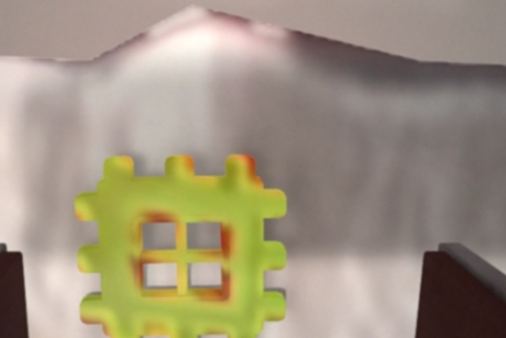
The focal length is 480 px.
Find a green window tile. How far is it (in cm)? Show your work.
Location: (115, 246)
Edges: (76, 256), (286, 253)
Span in pixels = √((286 - 76)² + (256 - 253)²) = 210 px
Real span ≈ 5.4 cm
Distance from the camera = focal length × real span / span in pixels = 480 × 5.4 / 210 = 12.3 cm
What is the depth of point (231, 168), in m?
0.121
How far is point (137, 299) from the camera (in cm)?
12.4
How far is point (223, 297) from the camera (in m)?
0.124
